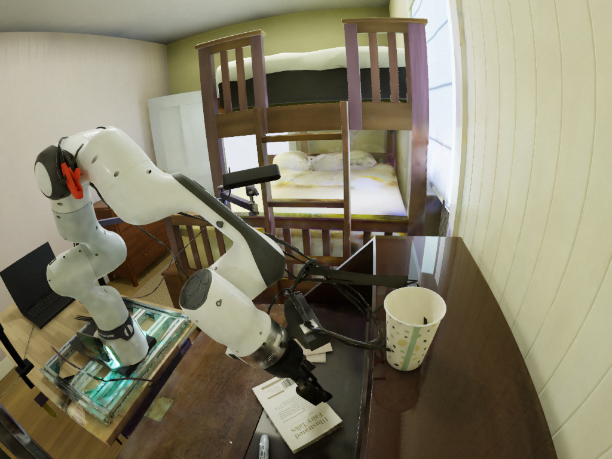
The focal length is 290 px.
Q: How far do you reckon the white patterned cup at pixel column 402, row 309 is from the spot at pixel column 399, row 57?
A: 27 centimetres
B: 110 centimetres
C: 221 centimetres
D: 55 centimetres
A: B: 110 centimetres
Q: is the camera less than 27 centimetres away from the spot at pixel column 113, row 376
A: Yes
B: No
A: B: No
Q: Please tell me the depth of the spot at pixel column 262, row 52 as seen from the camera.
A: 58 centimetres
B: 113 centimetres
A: B: 113 centimetres
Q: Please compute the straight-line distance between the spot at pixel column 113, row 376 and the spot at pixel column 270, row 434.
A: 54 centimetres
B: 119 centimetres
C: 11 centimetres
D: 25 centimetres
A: A: 54 centimetres
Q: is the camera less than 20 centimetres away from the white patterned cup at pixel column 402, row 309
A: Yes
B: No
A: B: No
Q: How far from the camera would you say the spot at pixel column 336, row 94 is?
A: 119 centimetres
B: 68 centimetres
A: A: 119 centimetres
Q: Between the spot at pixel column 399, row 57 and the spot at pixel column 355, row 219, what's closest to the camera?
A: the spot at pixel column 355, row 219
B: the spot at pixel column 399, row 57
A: B: the spot at pixel column 399, row 57
